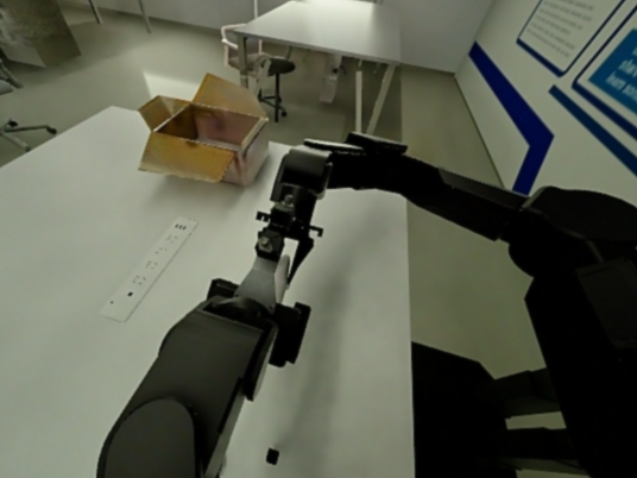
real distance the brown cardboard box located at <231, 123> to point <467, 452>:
112.8cm
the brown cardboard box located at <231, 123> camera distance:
84.6cm
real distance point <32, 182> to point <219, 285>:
82.8cm
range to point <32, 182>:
63.9cm
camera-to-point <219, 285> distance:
26.3cm
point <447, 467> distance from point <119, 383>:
97.5cm
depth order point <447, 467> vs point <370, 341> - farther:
point <447, 467>
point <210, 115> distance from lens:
83.8cm
